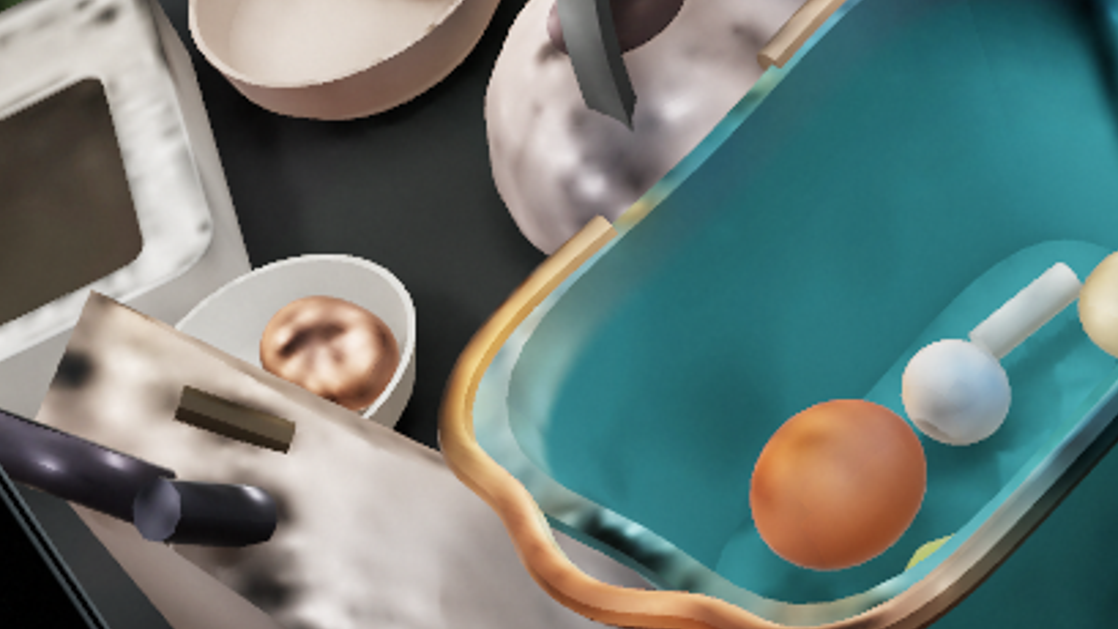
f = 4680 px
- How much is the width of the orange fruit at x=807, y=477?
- ~0.06 m
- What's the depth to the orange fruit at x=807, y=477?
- ~1.37 m
